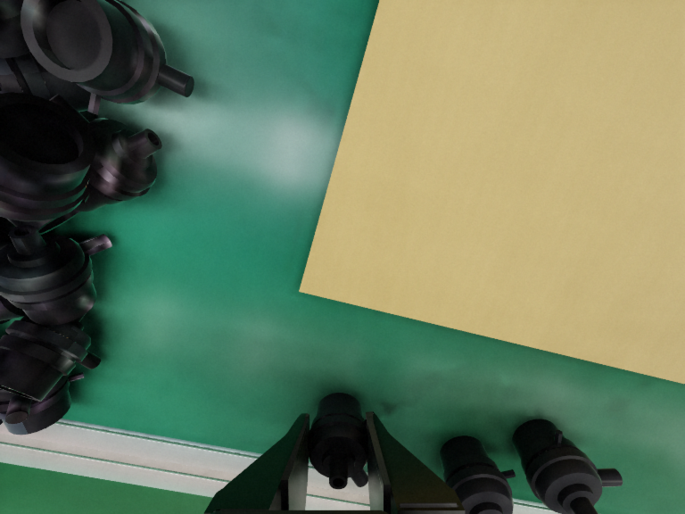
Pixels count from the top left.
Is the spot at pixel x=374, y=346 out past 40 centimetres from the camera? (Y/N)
N

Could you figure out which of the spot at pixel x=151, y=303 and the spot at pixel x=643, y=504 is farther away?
spot at pixel x=643, y=504

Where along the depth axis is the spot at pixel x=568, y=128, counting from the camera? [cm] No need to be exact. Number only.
15

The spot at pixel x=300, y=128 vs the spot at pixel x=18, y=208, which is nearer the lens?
spot at pixel x=18, y=208

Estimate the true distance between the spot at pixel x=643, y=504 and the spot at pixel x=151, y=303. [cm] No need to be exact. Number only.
34

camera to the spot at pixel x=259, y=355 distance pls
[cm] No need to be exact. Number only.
19

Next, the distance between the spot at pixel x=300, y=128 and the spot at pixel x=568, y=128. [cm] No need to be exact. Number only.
12

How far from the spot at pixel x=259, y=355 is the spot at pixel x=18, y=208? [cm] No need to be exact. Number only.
12

